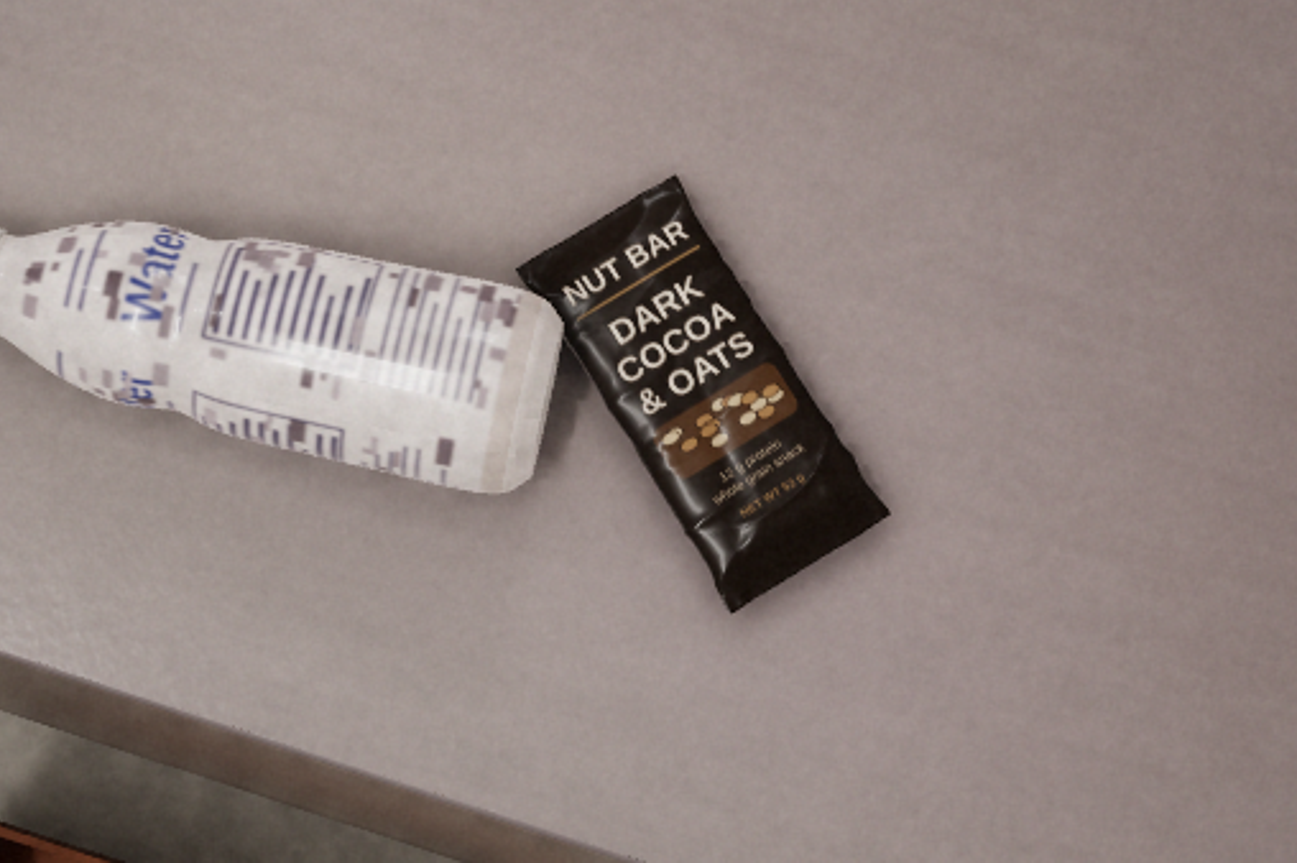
Prompt: How far is the black snack bar at column 690, row 435 away from the white plastic bottle at column 463, row 345?
Response: Roughly 9.6 centimetres.

Prompt: I'd like the distance from the camera to the white plastic bottle at column 463, row 345.
Response: Close to 103.7 centimetres.

Prompt: Please tell me how long the black snack bar is.
Response: It comes to about 13.2 centimetres.

Prompt: Ignore everything else; how wide is the black snack bar?
Response: It measures about 5.9 centimetres.

Prompt: Give the depth of the black snack bar relative to the camera.
Response: The camera is 109.3 centimetres from the black snack bar.

